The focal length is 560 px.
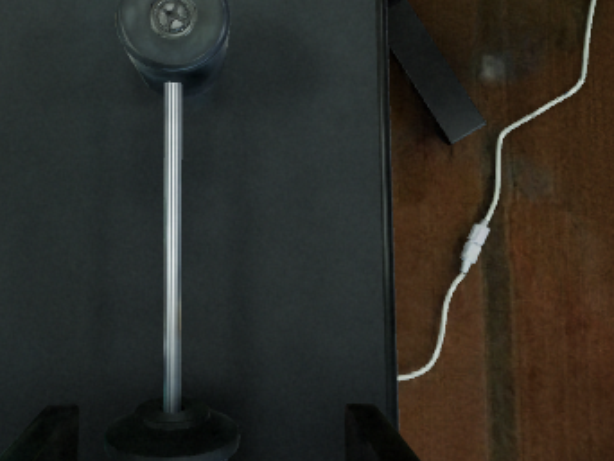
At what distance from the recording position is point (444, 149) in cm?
106.2

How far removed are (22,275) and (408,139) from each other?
3.148ft

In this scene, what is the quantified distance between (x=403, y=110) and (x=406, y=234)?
0.747 ft

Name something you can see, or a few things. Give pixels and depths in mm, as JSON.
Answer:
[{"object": "dark cylinder", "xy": [180, 34], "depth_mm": 118}, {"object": "white cable", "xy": [480, 232], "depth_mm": 1056}]

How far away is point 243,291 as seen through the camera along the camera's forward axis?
0.510ft

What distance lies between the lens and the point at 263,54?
15.4 centimetres

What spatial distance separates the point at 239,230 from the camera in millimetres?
155

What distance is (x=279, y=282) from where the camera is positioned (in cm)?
15.7

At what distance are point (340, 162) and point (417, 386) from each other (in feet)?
3.180

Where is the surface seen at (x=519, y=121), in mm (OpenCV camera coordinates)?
(380, -210, 1075)

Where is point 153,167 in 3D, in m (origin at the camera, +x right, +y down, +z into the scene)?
(-0.044, -0.018, 0.150)

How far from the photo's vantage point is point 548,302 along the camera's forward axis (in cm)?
110.2

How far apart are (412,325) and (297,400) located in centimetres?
92.9

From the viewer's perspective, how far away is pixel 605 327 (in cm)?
112.0

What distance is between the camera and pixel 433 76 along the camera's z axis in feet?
3.251
